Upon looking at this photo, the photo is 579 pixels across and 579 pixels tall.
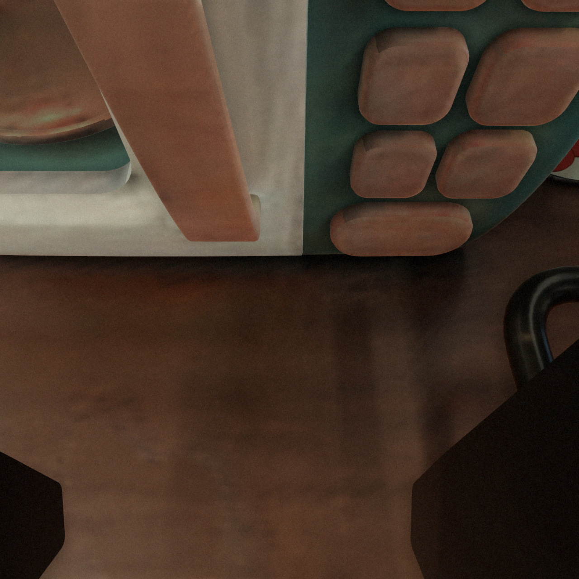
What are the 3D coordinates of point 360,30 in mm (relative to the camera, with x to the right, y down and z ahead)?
(12, -44, 75)

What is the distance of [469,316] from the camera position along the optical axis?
0.443 ft

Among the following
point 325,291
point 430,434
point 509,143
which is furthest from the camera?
point 325,291

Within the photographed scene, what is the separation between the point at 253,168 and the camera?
0.340ft

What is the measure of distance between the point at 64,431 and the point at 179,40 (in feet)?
0.345

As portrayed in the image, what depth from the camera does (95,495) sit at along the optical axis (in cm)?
11.3

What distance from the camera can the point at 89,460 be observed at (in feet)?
0.384

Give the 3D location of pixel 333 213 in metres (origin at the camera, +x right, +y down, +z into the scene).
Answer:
(0.012, -0.020, 0.119)

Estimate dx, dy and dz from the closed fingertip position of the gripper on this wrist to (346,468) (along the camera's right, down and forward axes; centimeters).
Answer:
(2.4, 0.7, 3.6)

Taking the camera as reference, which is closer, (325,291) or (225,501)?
(225,501)

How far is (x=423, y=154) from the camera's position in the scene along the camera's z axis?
0.093m

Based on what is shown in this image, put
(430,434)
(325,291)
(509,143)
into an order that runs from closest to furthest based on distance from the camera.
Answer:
(509,143), (430,434), (325,291)

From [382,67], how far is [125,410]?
0.106 metres

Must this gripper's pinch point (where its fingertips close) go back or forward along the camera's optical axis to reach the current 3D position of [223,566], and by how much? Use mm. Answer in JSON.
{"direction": "forward", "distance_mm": 26}

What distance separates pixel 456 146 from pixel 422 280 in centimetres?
5.5

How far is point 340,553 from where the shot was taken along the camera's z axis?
10.6 centimetres

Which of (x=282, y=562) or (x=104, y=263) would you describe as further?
(x=104, y=263)

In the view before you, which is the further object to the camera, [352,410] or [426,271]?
[426,271]

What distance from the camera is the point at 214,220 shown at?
0.100 metres

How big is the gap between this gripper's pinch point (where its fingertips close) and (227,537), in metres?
0.036

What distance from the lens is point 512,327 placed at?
9.1 centimetres

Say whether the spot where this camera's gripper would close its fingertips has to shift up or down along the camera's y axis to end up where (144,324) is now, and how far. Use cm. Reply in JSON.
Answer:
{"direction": "up", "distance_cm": 2.9}

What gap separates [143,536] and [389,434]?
0.067m

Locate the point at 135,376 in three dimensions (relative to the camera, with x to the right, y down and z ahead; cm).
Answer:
(-4.4, 2.5, 12.8)

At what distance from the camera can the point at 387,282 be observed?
0.141m

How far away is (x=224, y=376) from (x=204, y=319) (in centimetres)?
1.9

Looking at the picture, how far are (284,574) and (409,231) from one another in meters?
0.090
